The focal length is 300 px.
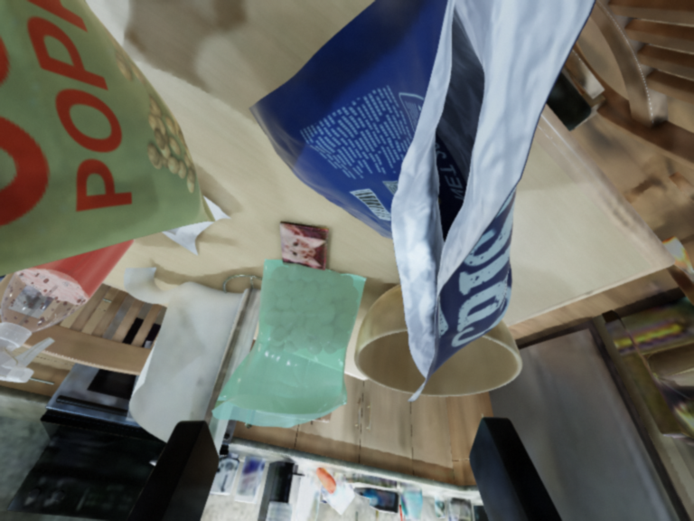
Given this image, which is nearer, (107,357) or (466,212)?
(466,212)

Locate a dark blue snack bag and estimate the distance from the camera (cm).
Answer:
(462, 95), 16.6 cm

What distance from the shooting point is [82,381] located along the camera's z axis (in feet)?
4.284

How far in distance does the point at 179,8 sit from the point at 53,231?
0.271 metres

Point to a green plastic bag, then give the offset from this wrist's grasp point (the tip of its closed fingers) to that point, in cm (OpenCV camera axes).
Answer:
[291,317], offset (-8.6, 4.3, 37.7)

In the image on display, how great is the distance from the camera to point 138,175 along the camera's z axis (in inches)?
6.27

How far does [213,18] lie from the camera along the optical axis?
0.280 m

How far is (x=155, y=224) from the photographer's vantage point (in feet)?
0.601

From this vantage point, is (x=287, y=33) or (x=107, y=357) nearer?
(x=287, y=33)

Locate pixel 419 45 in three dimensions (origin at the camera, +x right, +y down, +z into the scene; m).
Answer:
(0.024, -0.072, 0.102)

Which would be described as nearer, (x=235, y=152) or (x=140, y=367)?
(x=235, y=152)

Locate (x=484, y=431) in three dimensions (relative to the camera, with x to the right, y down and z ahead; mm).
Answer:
(37, 46, 81)

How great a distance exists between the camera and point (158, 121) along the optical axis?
0.185 metres

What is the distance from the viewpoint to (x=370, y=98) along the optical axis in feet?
0.540

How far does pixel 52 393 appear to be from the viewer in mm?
1312

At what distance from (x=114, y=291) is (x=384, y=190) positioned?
75.24 inches

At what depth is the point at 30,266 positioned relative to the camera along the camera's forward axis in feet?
0.392

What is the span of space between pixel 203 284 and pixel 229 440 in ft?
4.073

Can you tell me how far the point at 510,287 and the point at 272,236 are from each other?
37.2cm
